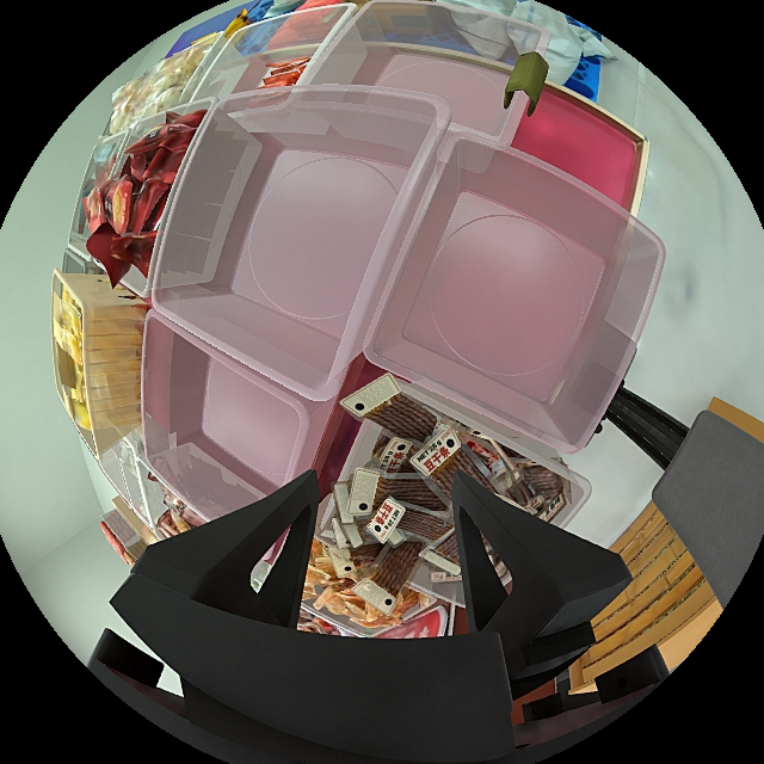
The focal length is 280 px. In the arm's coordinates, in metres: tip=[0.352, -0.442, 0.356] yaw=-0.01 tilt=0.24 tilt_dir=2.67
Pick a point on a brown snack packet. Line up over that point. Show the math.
Brown snack packet: pixel (399, 417)
Spot straight below the gripper: (437, 351)
Offset right in the picture ≈ -0.034 m
Offset up in the picture ≈ -0.058 m
Picture right, in the arm's axes = (cos(yaw), sin(yaw)) = (cos(-0.01), sin(-0.01)) = (1.000, -0.010)
Picture up, in the arm's axes = (-sin(yaw), cos(yaw)) = (0.010, 1.000)
Move = offset right × picture right + offset up × picture up = -0.034 × (1.000, -0.010) + (-0.058) × (0.010, 1.000) = (-0.035, -0.058) m
New position = tip + move = (0.352, -0.442) + (-0.035, -0.058) = (0.317, -0.500) m
Length of the move = √((-0.035)² + (-0.058)²) = 0.068 m
Lined up before the move (within 0.02 m)? 0.068 ≥ 0.02, so no
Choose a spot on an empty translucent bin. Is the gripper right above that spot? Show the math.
Empty translucent bin: pixel (295, 195)
Spot straight below the gripper: (437, 351)
Offset right in the picture ≈ -0.196 m
Offset up in the picture ≈ 0.244 m
Picture right, in the arm's axes = (cos(yaw), sin(yaw)) = (cos(-0.01), sin(-0.01)) = (1.000, -0.010)
Picture up, in the arm's axes = (-sin(yaw), cos(yaw)) = (0.010, 1.000)
Move = offset right × picture right + offset up × picture up = -0.196 × (1.000, -0.010) + 0.244 × (0.010, 1.000) = (-0.194, 0.246) m
New position = tip + move = (0.352, -0.442) + (-0.194, 0.246) = (0.158, -0.196) m
Length of the move = √((-0.194)² + 0.246²) = 0.313 m
Lined up (within 0.02 m)? 0.313 ≥ 0.02, so no
